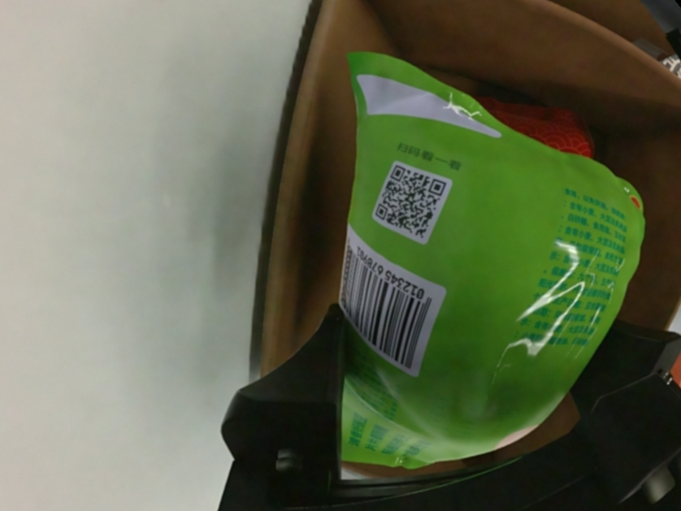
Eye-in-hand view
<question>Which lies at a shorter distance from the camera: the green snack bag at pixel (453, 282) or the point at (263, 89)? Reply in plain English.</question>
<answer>The closer one is the green snack bag at pixel (453, 282).</answer>
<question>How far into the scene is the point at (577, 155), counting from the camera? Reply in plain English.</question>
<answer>The point at (577, 155) sits about 78 mm away.</answer>
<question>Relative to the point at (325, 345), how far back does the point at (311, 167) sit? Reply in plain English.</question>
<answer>It's 62 mm farther away.</answer>
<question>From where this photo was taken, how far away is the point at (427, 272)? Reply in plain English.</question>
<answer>That's 71 mm.</answer>
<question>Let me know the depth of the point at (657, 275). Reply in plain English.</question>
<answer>Looks like 95 mm.</answer>
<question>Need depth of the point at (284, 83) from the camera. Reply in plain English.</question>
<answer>Close to 133 mm.</answer>
